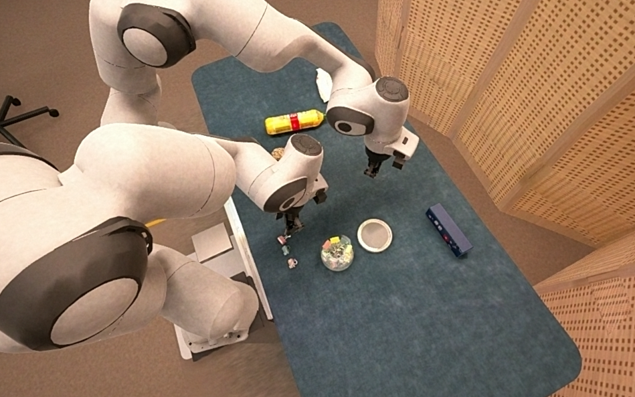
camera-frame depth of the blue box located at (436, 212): 92.5 cm
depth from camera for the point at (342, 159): 108.7 cm
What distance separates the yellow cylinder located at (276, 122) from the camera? 110.2 cm
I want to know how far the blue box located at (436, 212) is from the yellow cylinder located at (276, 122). 62.5 cm
